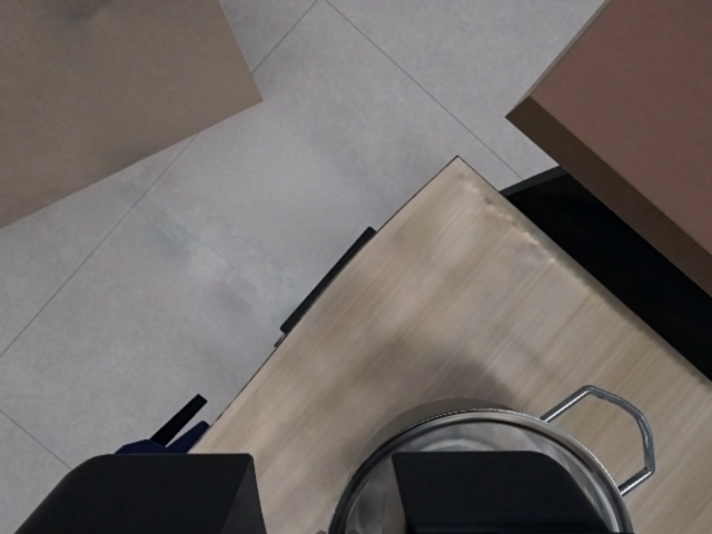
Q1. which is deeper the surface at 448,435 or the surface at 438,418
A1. the surface at 448,435

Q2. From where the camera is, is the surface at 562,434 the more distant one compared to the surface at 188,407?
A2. nope

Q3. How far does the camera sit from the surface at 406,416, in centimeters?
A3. 14.8 cm

